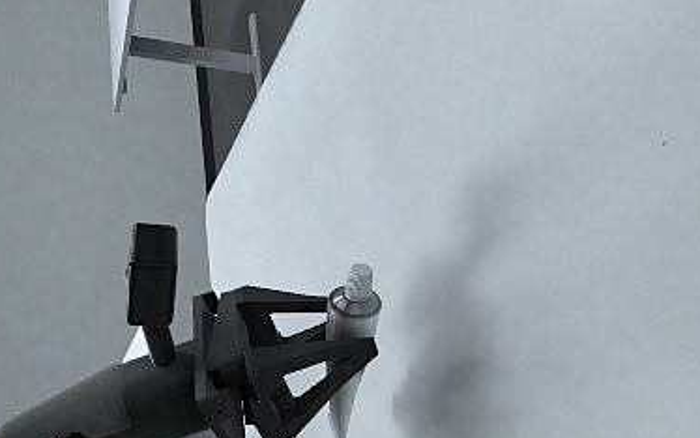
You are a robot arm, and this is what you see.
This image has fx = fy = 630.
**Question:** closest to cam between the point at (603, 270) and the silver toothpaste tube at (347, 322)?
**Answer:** the point at (603, 270)

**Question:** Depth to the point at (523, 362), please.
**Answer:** roughly 34.4 cm

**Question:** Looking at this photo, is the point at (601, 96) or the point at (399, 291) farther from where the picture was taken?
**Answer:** the point at (399, 291)

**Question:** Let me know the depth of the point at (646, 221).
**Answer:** roughly 26.7 cm

